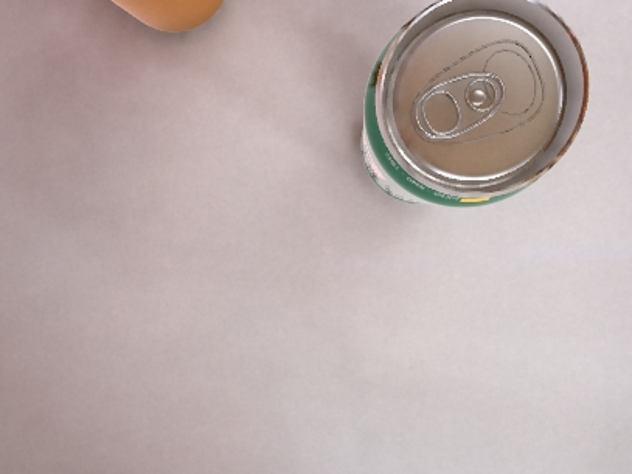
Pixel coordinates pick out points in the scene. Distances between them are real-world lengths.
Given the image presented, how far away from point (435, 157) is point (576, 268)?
0.447 feet

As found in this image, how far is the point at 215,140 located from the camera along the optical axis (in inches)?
8.65

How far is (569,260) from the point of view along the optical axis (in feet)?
0.69

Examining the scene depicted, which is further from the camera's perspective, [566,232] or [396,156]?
[566,232]

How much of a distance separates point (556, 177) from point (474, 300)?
0.07 metres

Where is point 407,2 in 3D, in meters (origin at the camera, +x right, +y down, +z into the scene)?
(0.042, -0.109, 0.208)

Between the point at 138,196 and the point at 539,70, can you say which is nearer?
the point at 539,70

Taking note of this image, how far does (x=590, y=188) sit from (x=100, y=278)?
24.6 cm

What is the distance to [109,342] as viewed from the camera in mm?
233

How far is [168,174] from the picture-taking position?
0.731 feet

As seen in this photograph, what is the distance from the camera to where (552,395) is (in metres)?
0.22

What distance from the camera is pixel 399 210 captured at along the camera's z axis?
0.706 feet

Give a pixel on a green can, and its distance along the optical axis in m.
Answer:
(508,69), 0.112 m

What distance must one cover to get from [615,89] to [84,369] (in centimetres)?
29.7

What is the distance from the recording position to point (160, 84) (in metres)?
0.22

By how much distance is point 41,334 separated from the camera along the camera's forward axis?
236 millimetres

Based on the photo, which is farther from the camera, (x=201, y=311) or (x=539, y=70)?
(x=201, y=311)

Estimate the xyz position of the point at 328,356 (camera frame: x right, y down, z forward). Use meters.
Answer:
(0.006, 0.061, 0.224)
